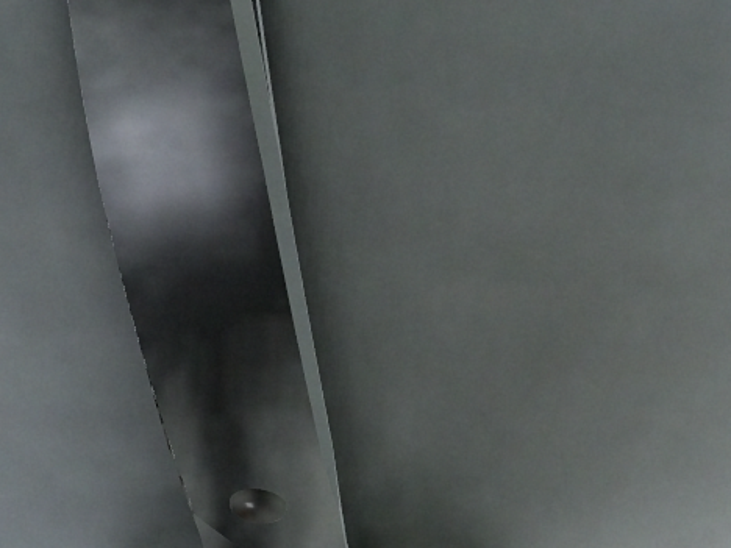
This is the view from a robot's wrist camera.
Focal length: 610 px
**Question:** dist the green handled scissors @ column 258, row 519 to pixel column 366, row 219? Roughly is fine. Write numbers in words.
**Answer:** one inch

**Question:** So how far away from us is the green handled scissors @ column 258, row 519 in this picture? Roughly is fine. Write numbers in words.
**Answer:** two inches

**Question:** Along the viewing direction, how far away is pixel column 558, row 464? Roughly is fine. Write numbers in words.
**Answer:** three inches

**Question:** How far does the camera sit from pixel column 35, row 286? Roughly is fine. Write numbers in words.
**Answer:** two inches

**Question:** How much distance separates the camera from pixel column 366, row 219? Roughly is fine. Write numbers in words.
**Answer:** two inches

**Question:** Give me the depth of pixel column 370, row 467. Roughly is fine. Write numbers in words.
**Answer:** three inches

